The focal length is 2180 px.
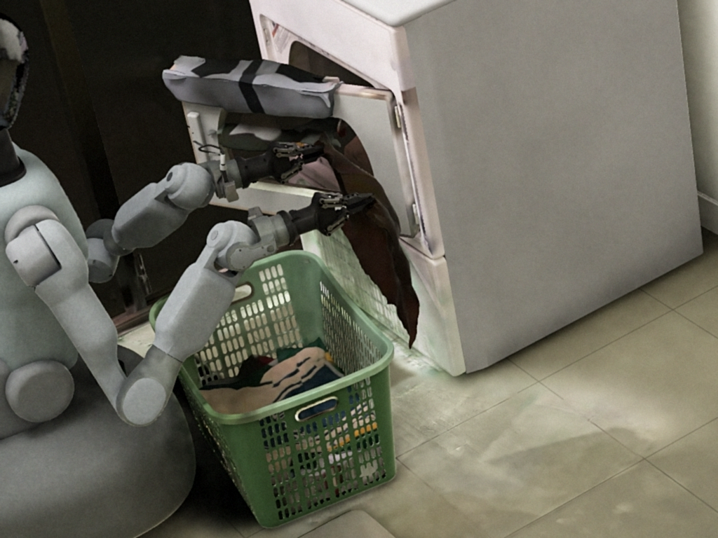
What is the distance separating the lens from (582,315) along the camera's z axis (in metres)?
5.030

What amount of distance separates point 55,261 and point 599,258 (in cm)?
138.2

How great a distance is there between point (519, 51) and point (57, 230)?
3.565ft

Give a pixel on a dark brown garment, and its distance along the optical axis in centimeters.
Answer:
(382, 221), 431.7 centimeters

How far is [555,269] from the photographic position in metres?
4.929

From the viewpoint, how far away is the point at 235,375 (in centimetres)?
493.7

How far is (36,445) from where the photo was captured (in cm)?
452.5

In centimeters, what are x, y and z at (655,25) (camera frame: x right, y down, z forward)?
(65.4, -53.6, 481.0)

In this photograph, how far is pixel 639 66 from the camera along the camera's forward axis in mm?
4831

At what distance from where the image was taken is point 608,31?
15.561 feet

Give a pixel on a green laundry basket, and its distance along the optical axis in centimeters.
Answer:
(306, 305), 493.0 centimeters

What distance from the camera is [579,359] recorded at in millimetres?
4925

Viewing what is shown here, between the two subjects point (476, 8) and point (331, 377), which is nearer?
point (476, 8)

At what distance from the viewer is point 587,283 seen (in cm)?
500.0

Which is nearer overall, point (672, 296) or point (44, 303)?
point (44, 303)

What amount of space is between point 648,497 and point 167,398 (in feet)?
3.330

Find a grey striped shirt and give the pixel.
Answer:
(264, 79)

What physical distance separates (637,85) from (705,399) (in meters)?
0.715

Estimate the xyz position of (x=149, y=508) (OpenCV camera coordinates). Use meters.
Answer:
(-0.435, 0.498, 4.540)

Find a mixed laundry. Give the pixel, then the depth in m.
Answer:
[262,361], 4.947 m

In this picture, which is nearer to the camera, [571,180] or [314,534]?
[314,534]
